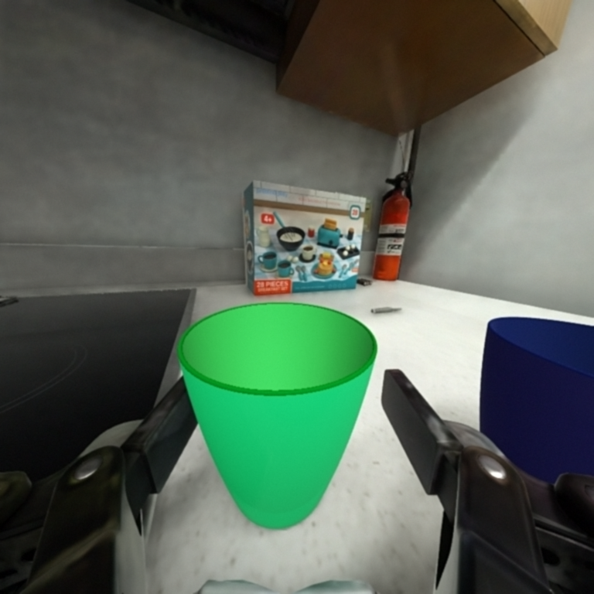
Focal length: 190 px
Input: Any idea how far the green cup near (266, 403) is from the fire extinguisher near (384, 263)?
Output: 73.4 cm
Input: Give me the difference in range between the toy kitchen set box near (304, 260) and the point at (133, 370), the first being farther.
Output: 29.9 cm
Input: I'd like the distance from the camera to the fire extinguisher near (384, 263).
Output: 69.1 cm
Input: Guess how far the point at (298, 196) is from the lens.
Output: 42.3 cm
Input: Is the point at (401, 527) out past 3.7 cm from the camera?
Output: yes
